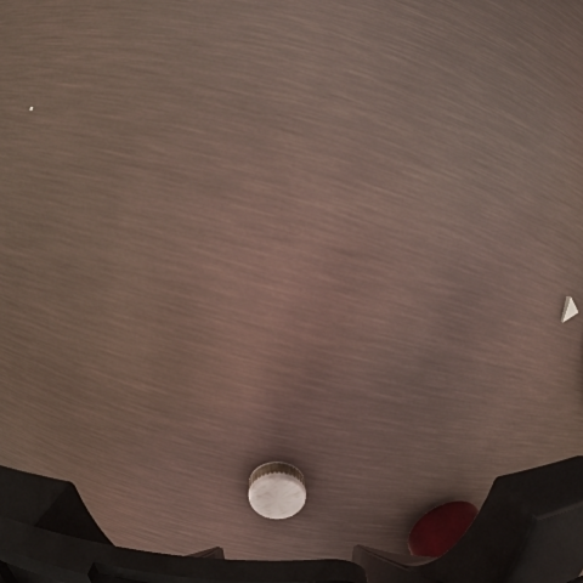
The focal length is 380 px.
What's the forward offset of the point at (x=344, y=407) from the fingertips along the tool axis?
approximately 6.4 centimetres
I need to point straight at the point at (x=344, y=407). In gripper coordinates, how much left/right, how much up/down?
2.9 centimetres to the right, 3.7 centimetres up
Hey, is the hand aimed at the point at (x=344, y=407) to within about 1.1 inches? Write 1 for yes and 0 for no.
0
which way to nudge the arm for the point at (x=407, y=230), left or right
right
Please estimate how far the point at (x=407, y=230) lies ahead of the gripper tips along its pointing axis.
approximately 6.9 centimetres
